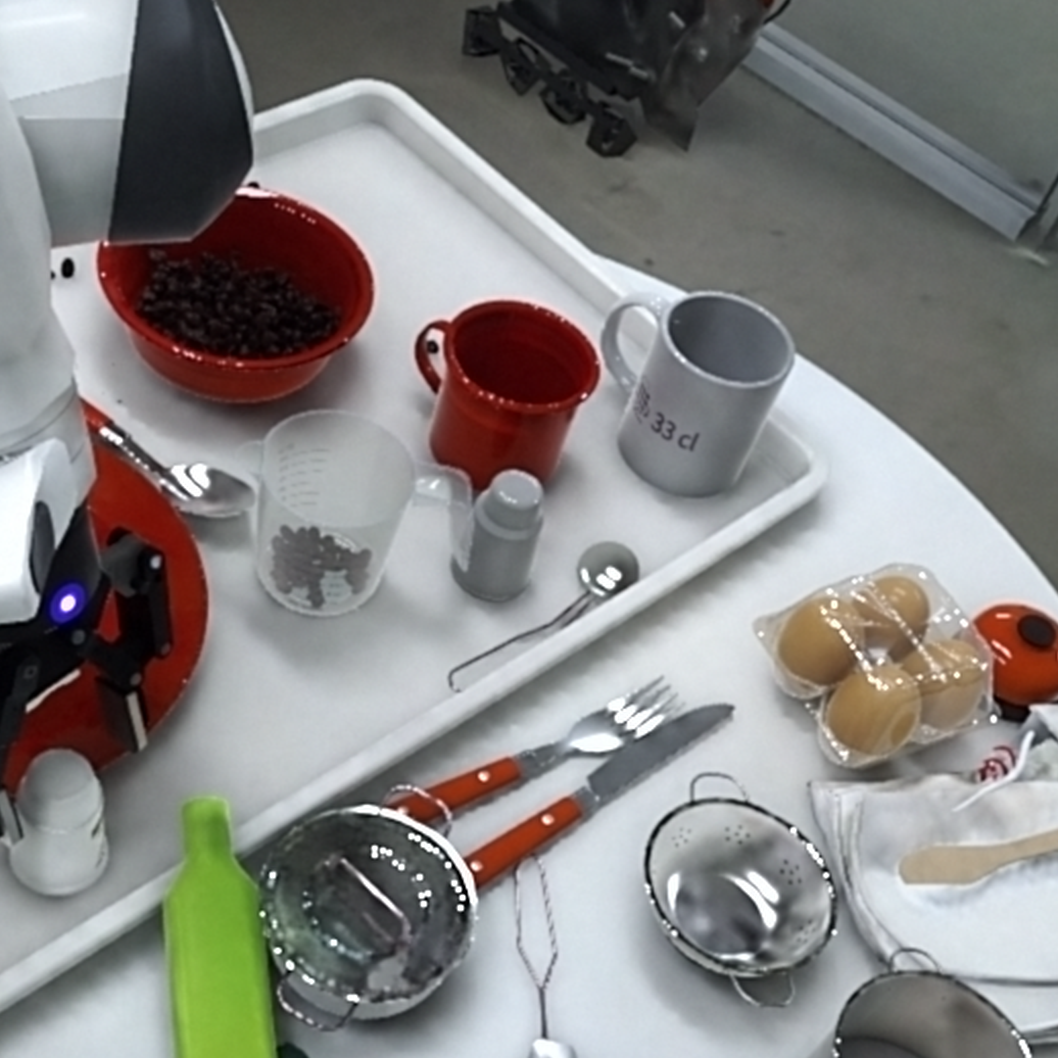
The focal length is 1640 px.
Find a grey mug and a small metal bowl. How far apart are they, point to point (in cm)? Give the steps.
Grey mug: at (713, 350), depth ≈ 100.2 cm
Small metal bowl: at (719, 897), depth ≈ 82.6 cm
Offset in the image plane ≈ 31.1 cm
Depth offset = 100.2 - 82.6 = 17.6 cm
Total distance = sqrt(offset in the image plane^2 + depth offset^2) = sqrt(31.1^2 + 17.6^2) = 35.7 cm
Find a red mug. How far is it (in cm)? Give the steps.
Position in the image: (495, 419)
Edges: (437, 401), (598, 384)
Span in pixels = sqrt((598 - 437)^2 + (401 - 384)^2) = 162 px
Actual span ≈ 9.3 cm
Distance from the camera = focal length * actual span / span in pixels = 1640 * 9.3 / 162 = 94.1 cm
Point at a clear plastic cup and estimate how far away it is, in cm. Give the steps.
Position in the image: (313, 552)
Edges: (257, 527), (471, 484)
Span in pixels = sqrt((471 - 257)^2 + (527 - 484)^2) = 218 px
Actual span ≈ 11.6 cm
Distance from the camera = focal length * actual span / span in pixels = 1640 * 11.6 / 218 = 87.3 cm
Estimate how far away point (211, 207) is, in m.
0.622
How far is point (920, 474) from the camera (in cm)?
105.8
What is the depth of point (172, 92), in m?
0.584
